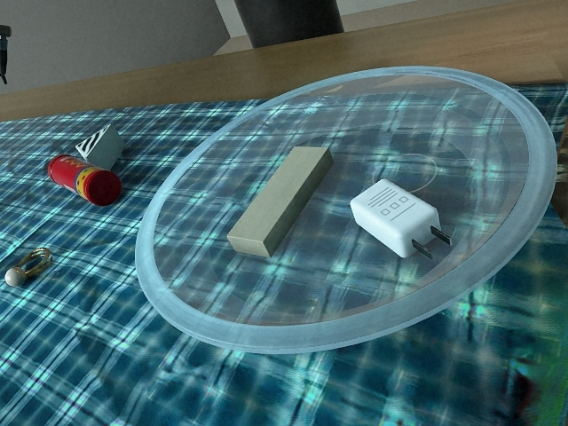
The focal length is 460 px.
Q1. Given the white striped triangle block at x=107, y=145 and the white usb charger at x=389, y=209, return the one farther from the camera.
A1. white striped triangle block

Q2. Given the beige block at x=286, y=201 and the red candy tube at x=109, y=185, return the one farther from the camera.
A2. red candy tube

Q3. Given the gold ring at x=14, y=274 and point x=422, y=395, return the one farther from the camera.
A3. gold ring at x=14, y=274

